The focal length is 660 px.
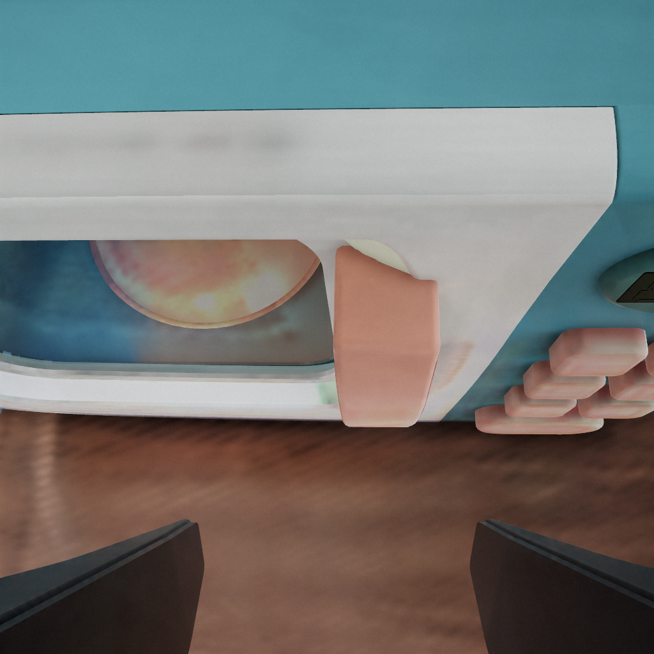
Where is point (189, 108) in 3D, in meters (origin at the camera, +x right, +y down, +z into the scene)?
(-0.018, -0.029, 0.088)

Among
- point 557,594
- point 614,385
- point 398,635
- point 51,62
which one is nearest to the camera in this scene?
point 557,594

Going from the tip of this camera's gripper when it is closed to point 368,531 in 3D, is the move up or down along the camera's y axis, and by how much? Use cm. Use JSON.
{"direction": "down", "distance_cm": 3.1}

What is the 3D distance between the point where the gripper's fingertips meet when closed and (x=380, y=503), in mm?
112

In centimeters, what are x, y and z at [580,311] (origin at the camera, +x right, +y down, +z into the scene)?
(4.7, -0.3, 12.4)

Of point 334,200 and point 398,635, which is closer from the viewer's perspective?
point 334,200

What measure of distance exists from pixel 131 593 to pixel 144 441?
0.518ft

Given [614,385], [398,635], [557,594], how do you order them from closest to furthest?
[557,594] → [614,385] → [398,635]

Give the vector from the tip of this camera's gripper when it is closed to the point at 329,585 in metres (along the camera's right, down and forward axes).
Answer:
(-0.001, 0.046, 0.100)

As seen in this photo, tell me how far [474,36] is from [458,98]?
0.41 inches

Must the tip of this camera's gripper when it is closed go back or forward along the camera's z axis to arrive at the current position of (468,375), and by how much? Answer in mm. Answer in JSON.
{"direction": "forward", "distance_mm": 57}

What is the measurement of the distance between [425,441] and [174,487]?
8.6 centimetres

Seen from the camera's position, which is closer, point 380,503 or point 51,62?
point 51,62

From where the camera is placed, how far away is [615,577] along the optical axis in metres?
0.062

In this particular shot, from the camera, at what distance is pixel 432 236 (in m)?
0.096

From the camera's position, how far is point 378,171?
0.086 meters

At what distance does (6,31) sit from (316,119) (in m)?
0.048

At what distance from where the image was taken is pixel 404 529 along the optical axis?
0.215 metres

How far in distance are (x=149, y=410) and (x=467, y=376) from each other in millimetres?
106

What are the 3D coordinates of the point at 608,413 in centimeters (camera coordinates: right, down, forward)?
(7.6, 2.4, 18.0)

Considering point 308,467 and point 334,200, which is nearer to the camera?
point 334,200

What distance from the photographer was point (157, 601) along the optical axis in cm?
8.3

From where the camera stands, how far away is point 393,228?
9.3 cm

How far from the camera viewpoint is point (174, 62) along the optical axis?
0.299ft

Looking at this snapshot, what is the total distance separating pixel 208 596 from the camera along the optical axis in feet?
0.686

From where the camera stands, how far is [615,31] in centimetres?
9.0
